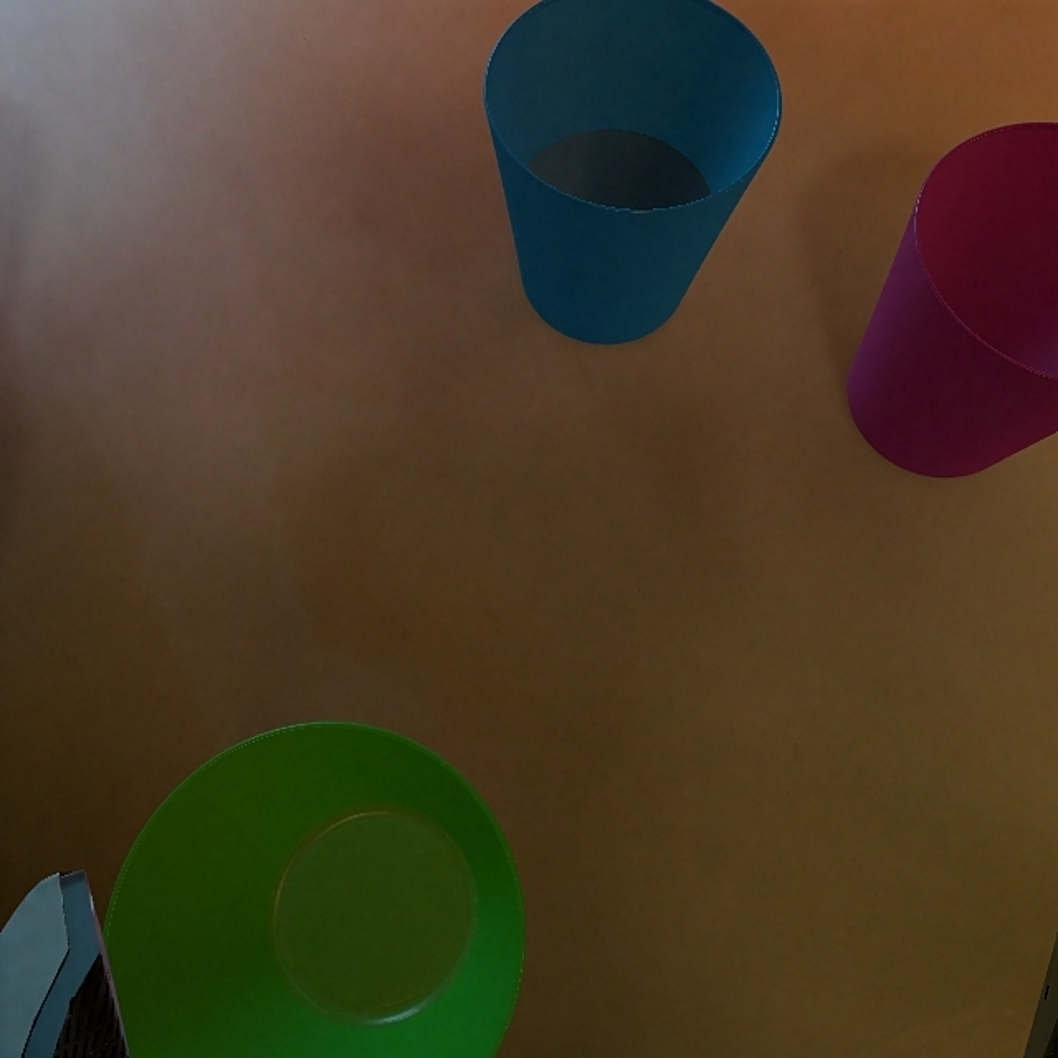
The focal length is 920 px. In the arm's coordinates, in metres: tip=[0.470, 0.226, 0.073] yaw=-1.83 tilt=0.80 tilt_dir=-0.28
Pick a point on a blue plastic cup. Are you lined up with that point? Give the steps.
Blue plastic cup: at (599, 200)
Spot straight below the gripper: (539, 847)
Offset right in the picture ≈ 0.019 m
Offset up in the picture ≈ 0.191 m
Picture right, in the arm's axes = (cos(yaw), sin(yaw)) = (cos(-1.83), sin(-1.83)) = (-0.256, -0.967)
Picture up, in the arm's axes = (-sin(yaw), cos(yaw)) = (0.967, -0.256)
Move = offset right * picture right + offset up * picture up = 0.019 * (-0.256, -0.967) + 0.191 * (0.967, -0.256) = (0.180, -0.067) m
Target = tip + move = (0.470, 0.226) + (0.180, -0.067) = (0.650, 0.159) m
Distance to move = sqrt(0.180^2 + (-0.067)^2) = 0.192 m
Lined up (within 0.02 m)? 0.192 >= 0.02, so no
